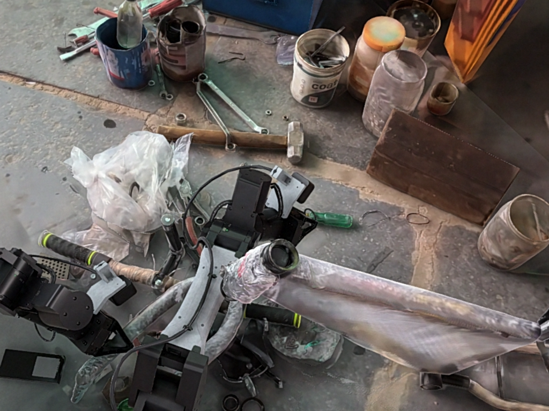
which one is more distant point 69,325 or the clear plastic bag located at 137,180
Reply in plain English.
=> The clear plastic bag located at 137,180, it's more distant.
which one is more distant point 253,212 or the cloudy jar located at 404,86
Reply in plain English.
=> The cloudy jar located at 404,86, it's more distant.
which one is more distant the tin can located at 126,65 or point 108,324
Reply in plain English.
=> The tin can located at 126,65, it's more distant.
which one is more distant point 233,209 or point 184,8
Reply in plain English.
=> Point 184,8, it's more distant.
